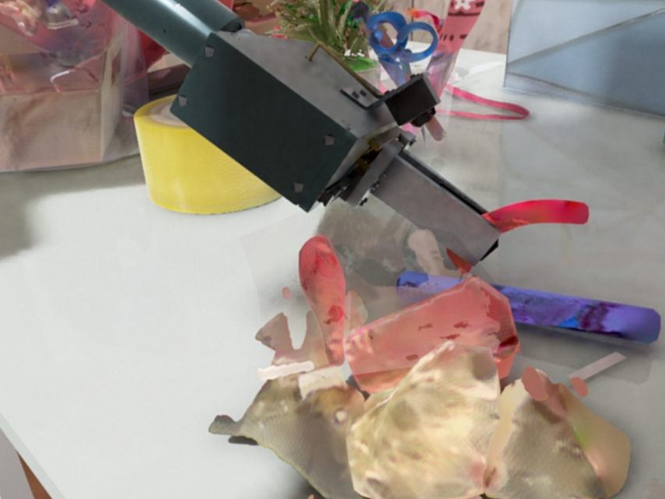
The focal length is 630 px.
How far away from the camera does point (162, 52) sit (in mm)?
722

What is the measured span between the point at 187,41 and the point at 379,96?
111 millimetres

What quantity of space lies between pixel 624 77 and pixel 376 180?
443 millimetres

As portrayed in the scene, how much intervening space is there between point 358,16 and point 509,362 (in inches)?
13.29

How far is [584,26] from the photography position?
0.66 metres

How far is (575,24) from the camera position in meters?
0.67

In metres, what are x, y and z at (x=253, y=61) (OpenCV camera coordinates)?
(-0.035, -0.085, 0.283)

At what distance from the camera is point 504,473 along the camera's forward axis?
0.746 feet

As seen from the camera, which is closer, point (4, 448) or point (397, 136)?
point (397, 136)

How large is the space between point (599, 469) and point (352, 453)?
0.09m

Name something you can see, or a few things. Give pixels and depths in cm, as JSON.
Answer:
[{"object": "pink pen", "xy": [466, 12], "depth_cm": 49.3}, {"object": "blue handled scissors", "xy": [395, 21], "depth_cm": 48.9}, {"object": "pinkish red curved strip", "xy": [570, 211], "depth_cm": 33.6}, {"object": "potted artificial plant", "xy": [311, 26], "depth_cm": 58.5}, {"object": "blue marker", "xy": [528, 302], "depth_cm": 31.7}]

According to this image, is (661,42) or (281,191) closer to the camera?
(281,191)

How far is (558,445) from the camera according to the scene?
0.776ft

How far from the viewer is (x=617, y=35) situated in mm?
641

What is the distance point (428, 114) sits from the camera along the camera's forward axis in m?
0.34

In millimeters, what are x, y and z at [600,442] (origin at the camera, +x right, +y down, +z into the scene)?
(102, 74, 241)

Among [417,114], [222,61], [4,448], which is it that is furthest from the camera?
[4,448]

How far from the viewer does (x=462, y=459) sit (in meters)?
0.22
